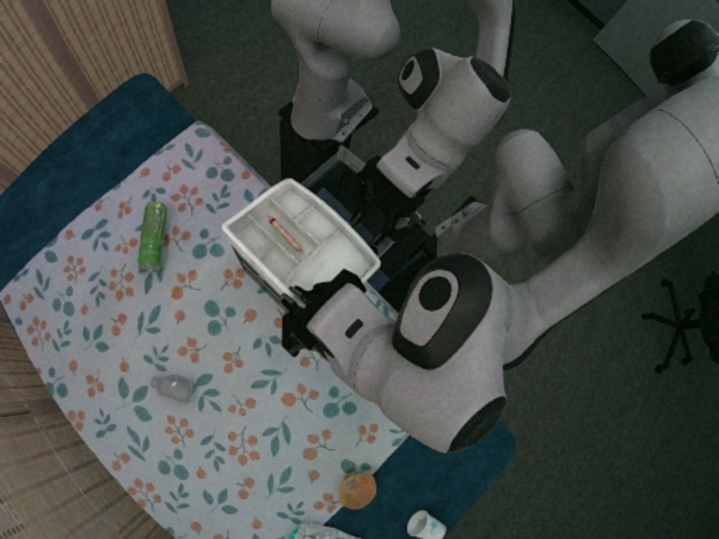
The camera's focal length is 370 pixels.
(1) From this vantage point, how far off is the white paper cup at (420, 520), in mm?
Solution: Roughly 711 mm.
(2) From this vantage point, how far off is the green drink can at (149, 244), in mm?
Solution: Roughly 706 mm.
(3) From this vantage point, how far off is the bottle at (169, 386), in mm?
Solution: Roughly 657 mm.
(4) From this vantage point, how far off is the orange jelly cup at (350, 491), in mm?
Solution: Roughly 659 mm.
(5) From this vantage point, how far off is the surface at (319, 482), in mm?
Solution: Roughly 703 mm.
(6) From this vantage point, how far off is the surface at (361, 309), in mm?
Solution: Roughly 366 mm.
